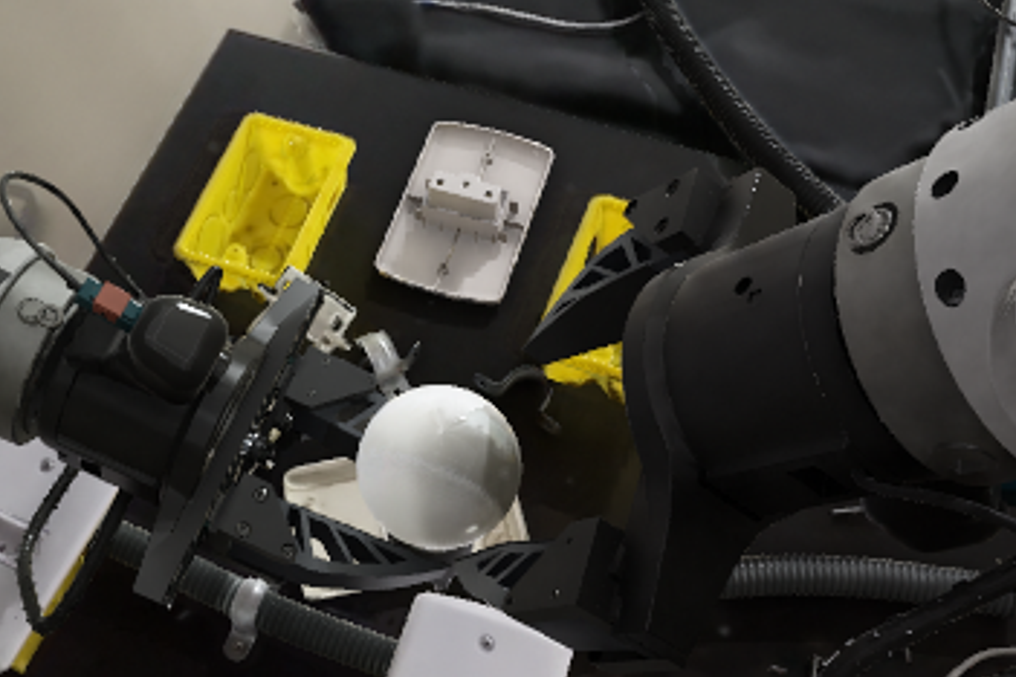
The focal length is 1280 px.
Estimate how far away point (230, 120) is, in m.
0.815
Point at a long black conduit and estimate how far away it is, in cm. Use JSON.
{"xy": [684, 59], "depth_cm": 80.9}
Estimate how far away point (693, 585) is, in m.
0.322
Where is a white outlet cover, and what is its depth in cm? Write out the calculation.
Pixel: (481, 235)
Endpoints: (405, 188), (526, 234)
Size in pixels = √((526 - 405)² + (234 - 188)²) = 129 px
Real size ≈ 7.8 cm
Distance from the camera = focal length · real size / size in pixels = 1280 · 7.8 / 129 = 77.4 cm
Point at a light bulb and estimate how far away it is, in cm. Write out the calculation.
Pixel: (441, 496)
Endpoints: (379, 412), (494, 527)
Size in pixels = √((494 - 379)² + (527 - 412)²) = 163 px
Real size ≈ 5.7 cm
Distance from the camera = focal length · real size / size in pixels = 1280 · 5.7 / 163 = 44.8 cm
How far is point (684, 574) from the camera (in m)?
0.321
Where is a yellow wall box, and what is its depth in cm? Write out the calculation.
Pixel: (273, 206)
Endpoints: (211, 177), (323, 233)
Size in pixels = √((323 - 211)² + (233 - 177)²) = 125 px
Real size ≈ 7.3 cm
Distance from the camera = focal length · real size / size in pixels = 1280 · 7.3 / 125 = 74.8 cm
